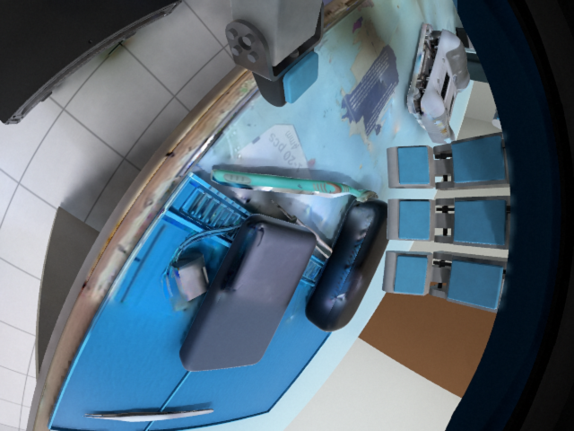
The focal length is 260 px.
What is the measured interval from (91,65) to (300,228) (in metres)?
0.937

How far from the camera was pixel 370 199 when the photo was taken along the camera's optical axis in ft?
0.805

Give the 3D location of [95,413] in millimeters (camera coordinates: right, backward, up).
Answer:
(-153, -121, -158)

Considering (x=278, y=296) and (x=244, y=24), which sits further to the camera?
(x=278, y=296)

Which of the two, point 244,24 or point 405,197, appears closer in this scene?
point 244,24

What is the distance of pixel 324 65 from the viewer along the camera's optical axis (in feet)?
0.579

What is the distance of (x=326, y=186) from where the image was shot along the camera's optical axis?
203 millimetres

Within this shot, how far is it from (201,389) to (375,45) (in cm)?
37.8

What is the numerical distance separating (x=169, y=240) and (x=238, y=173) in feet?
0.187

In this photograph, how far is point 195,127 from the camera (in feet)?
0.450

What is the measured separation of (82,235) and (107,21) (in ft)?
2.095

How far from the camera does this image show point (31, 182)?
566 millimetres

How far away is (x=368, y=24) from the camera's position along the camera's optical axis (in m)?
0.194

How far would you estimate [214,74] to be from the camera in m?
0.921

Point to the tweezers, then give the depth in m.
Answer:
(148, 416), 0.152 m

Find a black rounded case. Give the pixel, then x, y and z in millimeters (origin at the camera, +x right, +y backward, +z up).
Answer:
[354,266], at (63, -232, -47)

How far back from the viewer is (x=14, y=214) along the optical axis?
53.7cm

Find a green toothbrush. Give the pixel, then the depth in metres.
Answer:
[229,177], 0.147 metres

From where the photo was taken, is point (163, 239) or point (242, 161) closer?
point (163, 239)

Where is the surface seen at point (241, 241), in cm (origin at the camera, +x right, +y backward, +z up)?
(-2.8, -15.6, -1.6)
